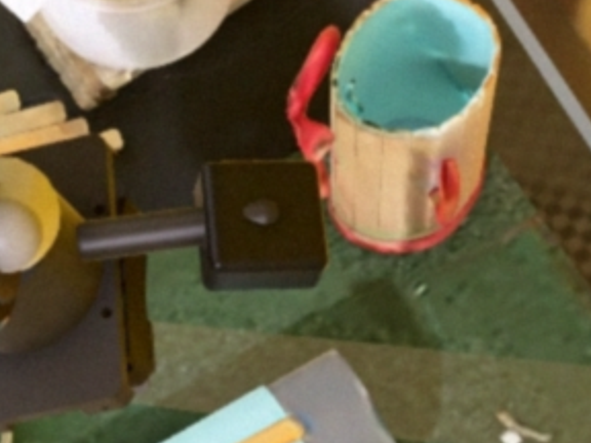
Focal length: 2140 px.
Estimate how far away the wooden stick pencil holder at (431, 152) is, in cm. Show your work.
Real size ~ 8.7 cm
Opposite edges: (287, 102), (487, 129)
Apparent size = sqrt((487 - 287)**2 + (129 - 102)**2) = 202 px
Depth = focal length * real size / apparent size = 2140 * 8.7 / 202 = 92.2 cm
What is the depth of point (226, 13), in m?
1.047
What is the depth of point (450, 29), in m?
0.926
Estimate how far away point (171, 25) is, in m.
0.971
